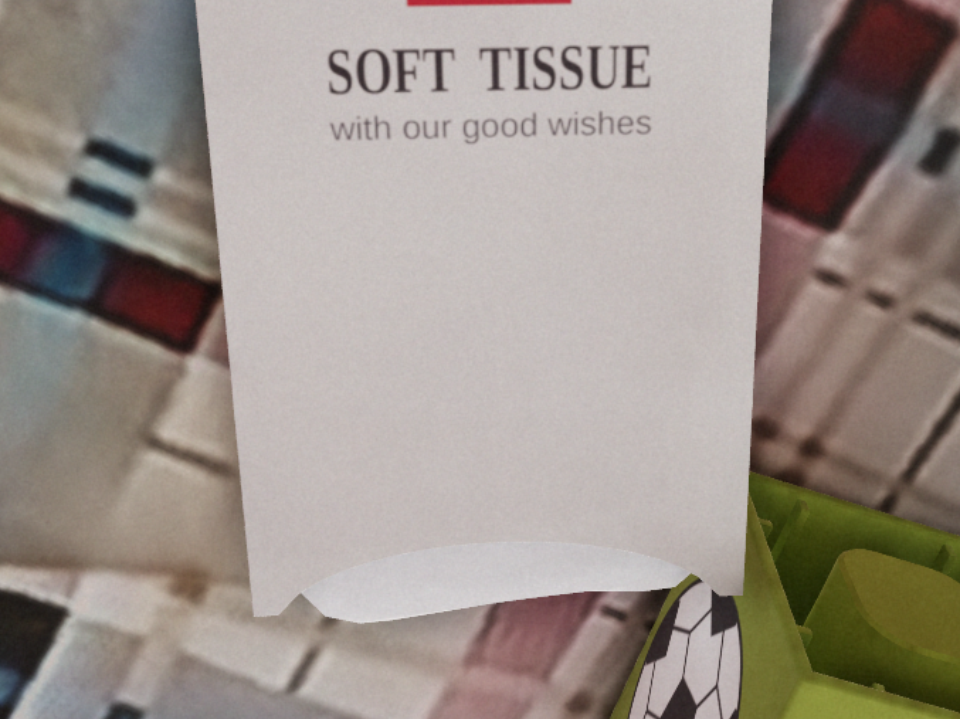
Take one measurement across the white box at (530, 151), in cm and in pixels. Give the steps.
True span ≈ 4.1 cm
Opposite edges: (210, 151), (763, 151)
Span in pixels = 763 - 210 = 553 px
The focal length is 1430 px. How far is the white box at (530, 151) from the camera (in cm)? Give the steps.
Distance from the camera = focal length · true span / span in pixels = 1430 · 4.1 / 553 = 10.6 cm
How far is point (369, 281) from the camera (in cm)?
10.8
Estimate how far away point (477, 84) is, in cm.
10.3
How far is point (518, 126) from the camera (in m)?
0.10
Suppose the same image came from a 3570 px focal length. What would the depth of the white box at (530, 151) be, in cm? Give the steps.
Distance from the camera = focal length · true span / span in pixels = 3570 · 4.1 / 553 = 26.5 cm
